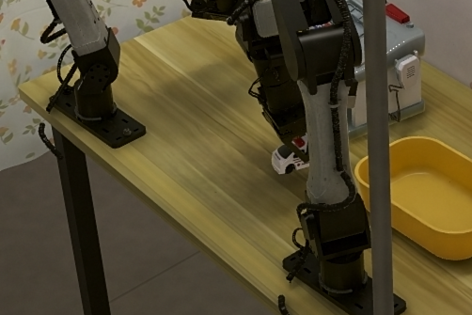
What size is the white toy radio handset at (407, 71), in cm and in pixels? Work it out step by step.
Actual span ≈ 5.5 cm
Opposite edges: (407, 55), (407, 89)
Apparent span = 89 − 55 = 34 px
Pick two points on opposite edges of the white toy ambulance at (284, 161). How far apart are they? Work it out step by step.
Actual span ≈ 4.8 cm
Opposite edges: (272, 153), (297, 170)
Apparent span = √((297 − 272)² + (170 − 153)²) = 30 px
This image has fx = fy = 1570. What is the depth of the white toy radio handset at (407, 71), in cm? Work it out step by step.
Distance from the camera = focal length × actual span / apparent span = 1570 × 5.5 / 34 = 254.0 cm
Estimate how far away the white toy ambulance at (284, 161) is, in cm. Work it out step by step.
Distance from the camera = focal length × actual span / apparent span = 1570 × 4.8 / 30 = 251.2 cm
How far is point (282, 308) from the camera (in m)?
2.209
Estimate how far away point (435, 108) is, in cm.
262.6
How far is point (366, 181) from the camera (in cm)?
242.2
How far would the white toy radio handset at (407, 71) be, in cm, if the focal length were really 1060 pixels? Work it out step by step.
Distance from the camera = focal length × actual span / apparent span = 1060 × 5.5 / 34 = 171.5 cm
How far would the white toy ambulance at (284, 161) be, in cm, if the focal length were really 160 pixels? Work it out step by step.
Distance from the camera = focal length × actual span / apparent span = 160 × 4.8 / 30 = 25.6 cm
